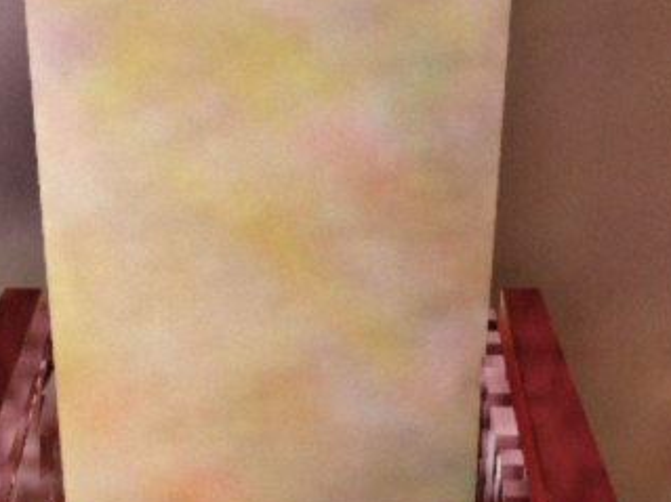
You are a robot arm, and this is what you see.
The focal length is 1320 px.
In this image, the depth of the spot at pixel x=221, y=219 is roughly 4.7 in.
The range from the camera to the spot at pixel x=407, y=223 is 4.8 in.
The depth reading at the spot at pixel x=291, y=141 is 4.6 in.
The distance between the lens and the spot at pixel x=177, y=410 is 5.0 in.
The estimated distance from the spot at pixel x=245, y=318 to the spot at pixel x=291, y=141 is 0.7 in.
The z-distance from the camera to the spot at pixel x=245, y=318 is 4.9 in.
